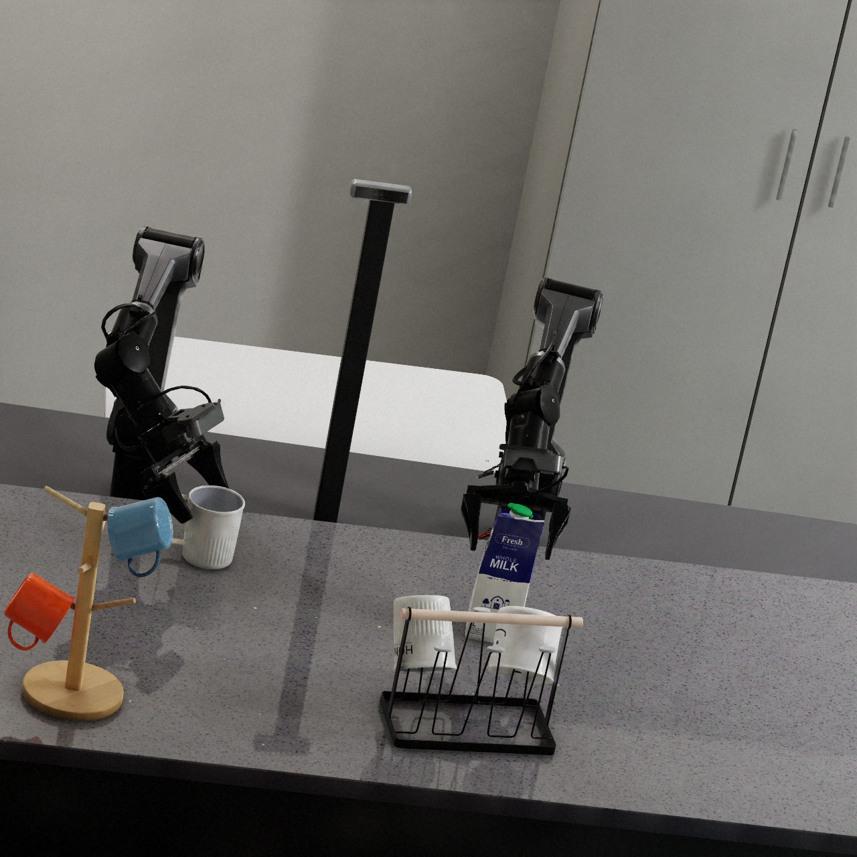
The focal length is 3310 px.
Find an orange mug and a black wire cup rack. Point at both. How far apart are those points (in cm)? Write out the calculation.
Orange mug: pixel (29, 600), depth ≈ 429.1 cm
Black wire cup rack: pixel (547, 620), depth ≈ 442.2 cm
Gap across the image ≈ 67.6 cm
Depth gap = 442.2 - 429.1 = 13.1 cm
Total distance = √(gap across the image² + depth gap²) = √(67.6² + 13.1²) = 68.9 cm
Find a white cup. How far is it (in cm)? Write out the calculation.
Position in the image: (211, 542)
Edge pixels: (198, 567), (216, 486)
Apparent span = √((216 - 198)² + (567 - 486)²) = 83 px
True span ≈ 12.2 cm
Distance = focal length × true span / apparent span = 3310 × 12.2 / 83 = 486.5 cm
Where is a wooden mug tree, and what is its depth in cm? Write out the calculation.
Position in the image: (96, 685)
Edge pixels: (70, 720), (94, 502)
Apparent span = √((94 - 70)² + (720 - 502)²) = 219 px
True span ≈ 29.6 cm
Distance = focal length × true span / apparent span = 3310 × 29.6 / 219 = 447.4 cm
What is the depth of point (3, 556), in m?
4.686
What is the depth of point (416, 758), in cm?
439.0
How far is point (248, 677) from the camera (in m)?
4.503
